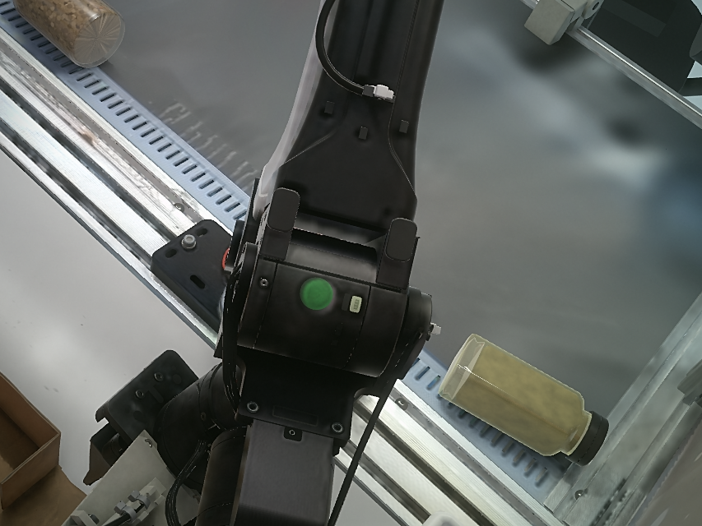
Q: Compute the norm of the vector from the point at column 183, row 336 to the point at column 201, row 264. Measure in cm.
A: 6.5cm
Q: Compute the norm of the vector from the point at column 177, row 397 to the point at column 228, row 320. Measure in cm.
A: 12.0cm
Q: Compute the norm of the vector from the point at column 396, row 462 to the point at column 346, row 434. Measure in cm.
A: 29.6cm
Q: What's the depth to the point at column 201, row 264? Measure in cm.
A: 75.2cm
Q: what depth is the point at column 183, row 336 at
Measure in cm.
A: 72.2cm
